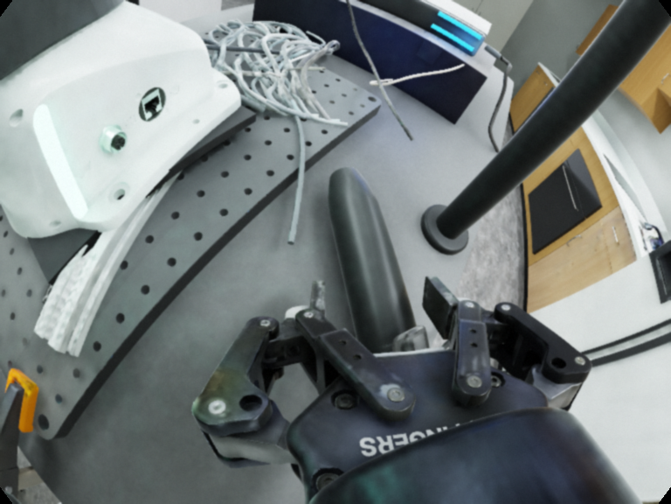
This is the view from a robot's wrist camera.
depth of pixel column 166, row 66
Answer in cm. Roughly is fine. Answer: 13cm.
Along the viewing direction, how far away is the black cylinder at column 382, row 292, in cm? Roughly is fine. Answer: Roughly 16cm from the viewpoint.
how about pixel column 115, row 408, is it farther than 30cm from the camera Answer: No.
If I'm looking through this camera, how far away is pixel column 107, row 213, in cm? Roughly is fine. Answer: It's about 13cm away.
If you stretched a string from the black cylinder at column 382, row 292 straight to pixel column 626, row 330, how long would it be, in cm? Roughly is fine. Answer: I get 110cm.
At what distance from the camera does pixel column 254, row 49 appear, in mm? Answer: It's about 248mm away.
